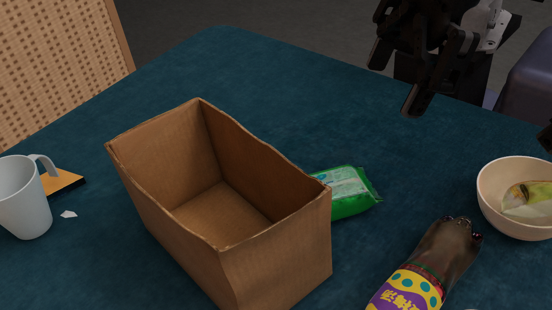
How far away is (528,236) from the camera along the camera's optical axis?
0.599 m

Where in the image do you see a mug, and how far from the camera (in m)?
[20, 210], 0.662 m

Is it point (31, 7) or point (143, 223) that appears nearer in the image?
point (143, 223)

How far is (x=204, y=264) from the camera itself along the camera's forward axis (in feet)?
1.742

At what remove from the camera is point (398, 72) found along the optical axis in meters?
1.020

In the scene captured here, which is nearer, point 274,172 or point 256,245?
point 256,245

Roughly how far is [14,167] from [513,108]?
81.7 cm

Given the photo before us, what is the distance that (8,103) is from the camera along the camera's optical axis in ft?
4.097

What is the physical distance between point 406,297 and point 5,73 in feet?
3.628

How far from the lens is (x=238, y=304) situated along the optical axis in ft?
1.717

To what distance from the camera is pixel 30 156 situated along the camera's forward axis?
0.719m

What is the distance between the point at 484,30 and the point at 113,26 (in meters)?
1.017

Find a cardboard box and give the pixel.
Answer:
(189, 196)

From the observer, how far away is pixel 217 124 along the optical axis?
26.23 inches

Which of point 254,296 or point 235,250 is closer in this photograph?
point 235,250

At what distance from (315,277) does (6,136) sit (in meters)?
1.004

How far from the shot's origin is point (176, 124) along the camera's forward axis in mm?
666

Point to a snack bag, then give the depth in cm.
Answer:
(531, 197), 58.4 cm

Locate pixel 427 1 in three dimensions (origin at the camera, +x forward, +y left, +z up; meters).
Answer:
(0.482, -0.144, 0.146)

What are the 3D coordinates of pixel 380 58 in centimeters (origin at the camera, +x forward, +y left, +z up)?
(57.3, -11.8, 10.9)
